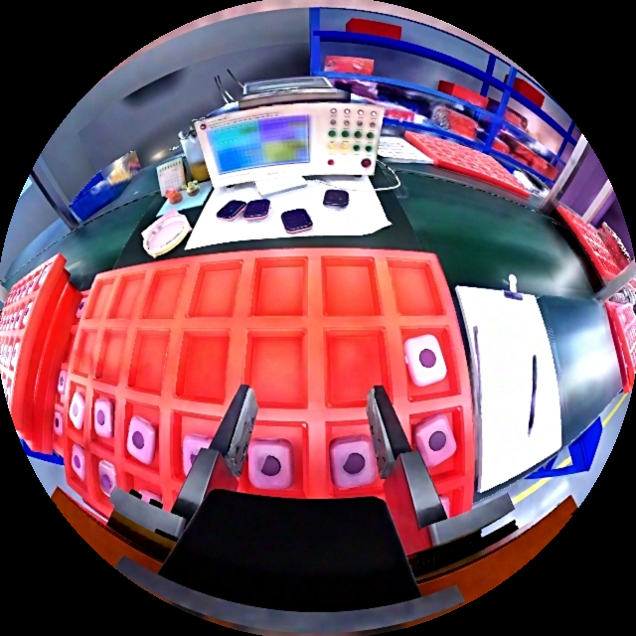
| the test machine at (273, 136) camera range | 25 centimeters. |
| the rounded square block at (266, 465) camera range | 15 centimeters. |
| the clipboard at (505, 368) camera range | 23 centimeters. |
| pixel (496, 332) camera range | 26 centimeters. |
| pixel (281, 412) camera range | 16 centimeters. |
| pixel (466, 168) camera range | 51 centimeters. |
